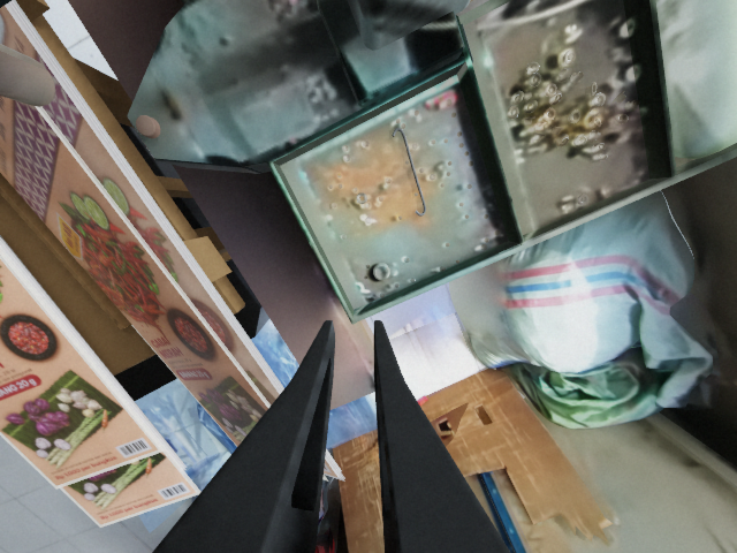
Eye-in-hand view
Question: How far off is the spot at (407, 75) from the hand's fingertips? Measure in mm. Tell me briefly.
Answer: 149 mm.

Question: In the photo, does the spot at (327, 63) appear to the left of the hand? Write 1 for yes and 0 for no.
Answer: 1

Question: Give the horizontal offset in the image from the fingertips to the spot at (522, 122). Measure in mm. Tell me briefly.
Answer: 112 mm to the right, approximately.

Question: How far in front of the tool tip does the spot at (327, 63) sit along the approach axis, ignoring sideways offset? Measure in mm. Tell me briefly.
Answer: About 138 mm along the axis.

